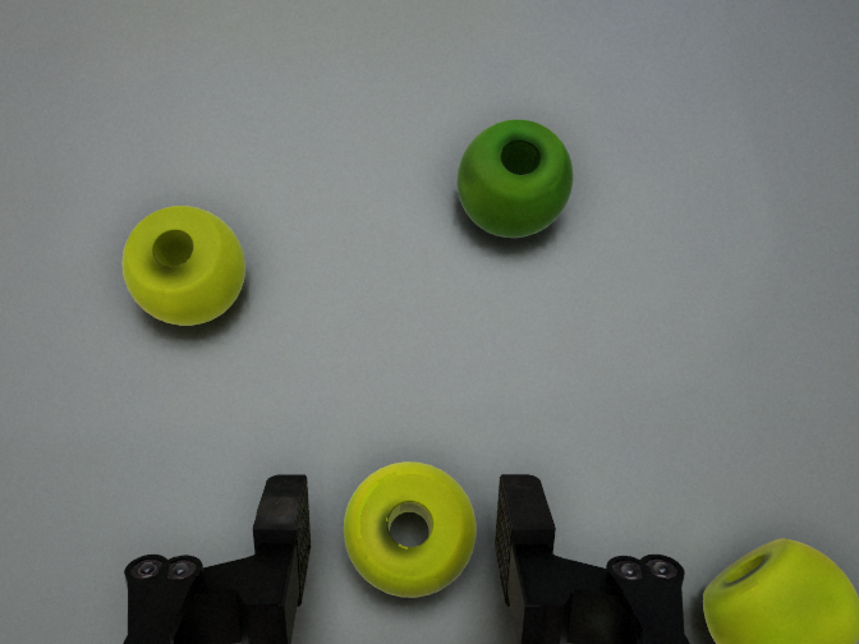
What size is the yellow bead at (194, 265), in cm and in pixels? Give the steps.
Real span ≈ 2.8 cm
Edge pixels: (123, 265), (245, 265)
Span in pixels = 245 - 123 = 122 px
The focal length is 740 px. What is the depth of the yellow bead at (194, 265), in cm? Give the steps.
Depth = focal length · real span / span in pixels = 740 · 2.8 / 122 = 17.0 cm
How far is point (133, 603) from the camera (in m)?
0.115
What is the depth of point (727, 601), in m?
0.144
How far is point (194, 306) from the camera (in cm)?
17.0
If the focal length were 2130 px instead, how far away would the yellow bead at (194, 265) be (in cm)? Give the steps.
Depth = focal length · real span / span in pixels = 2130 · 2.8 / 122 = 48.9 cm
